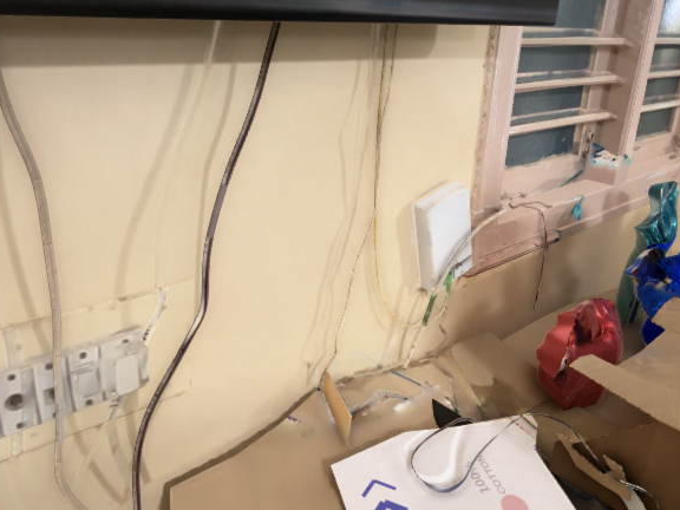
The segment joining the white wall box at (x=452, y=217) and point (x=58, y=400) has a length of 46.7 centimeters.
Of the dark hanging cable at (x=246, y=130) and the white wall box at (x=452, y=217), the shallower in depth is the dark hanging cable.
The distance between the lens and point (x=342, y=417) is 62.8 centimeters.
